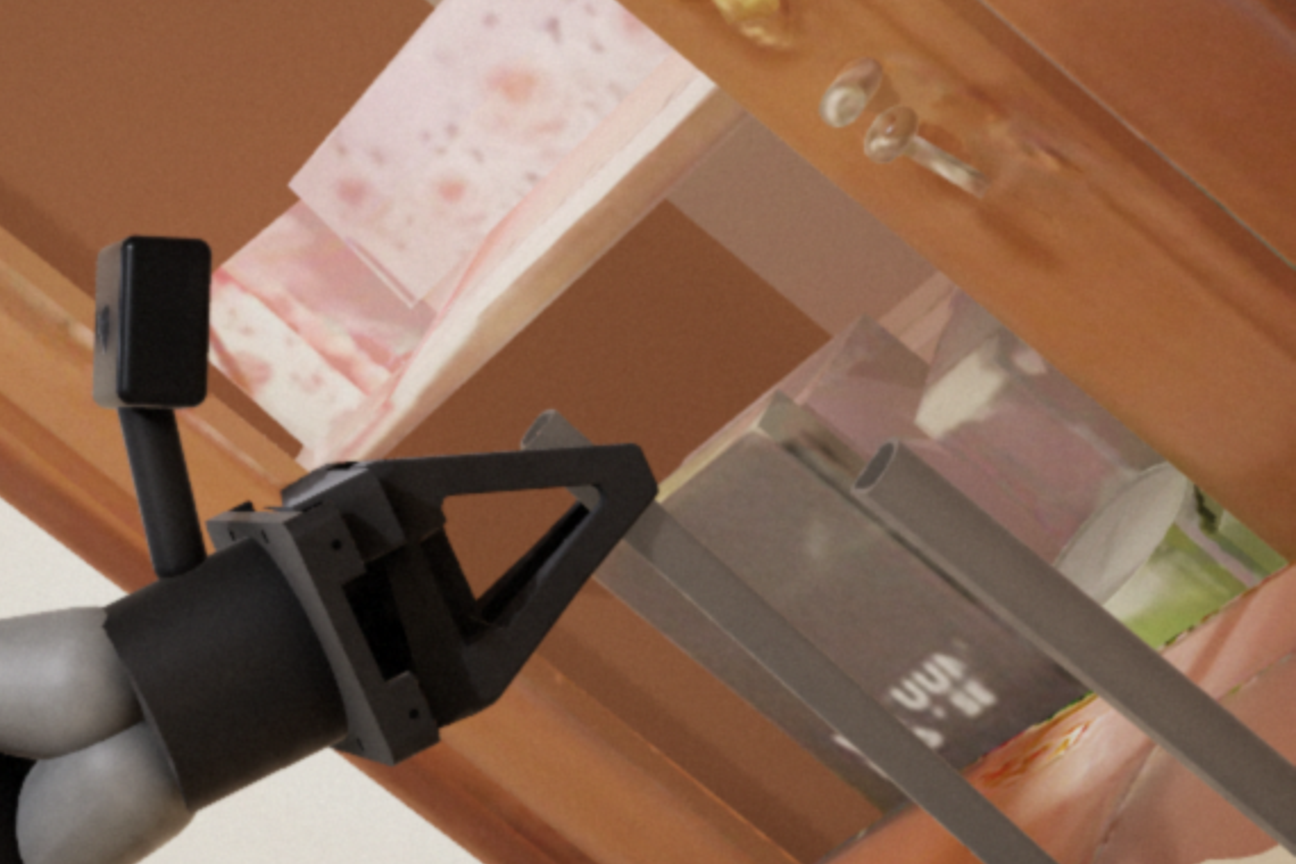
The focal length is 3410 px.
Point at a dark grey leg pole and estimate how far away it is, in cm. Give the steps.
Position in the image: (1228, 749)
Edge pixels: (1070, 672), (1116, 616)
Apparent size = √((1116 - 1070)² + (672 - 616)²) = 72 px
True size ≈ 1.4 cm
Distance from the camera = focal length × true size / apparent size = 3410 × 1.4 / 72 = 66.3 cm
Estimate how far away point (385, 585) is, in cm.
84.8
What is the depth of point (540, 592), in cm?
86.0
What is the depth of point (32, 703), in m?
0.833
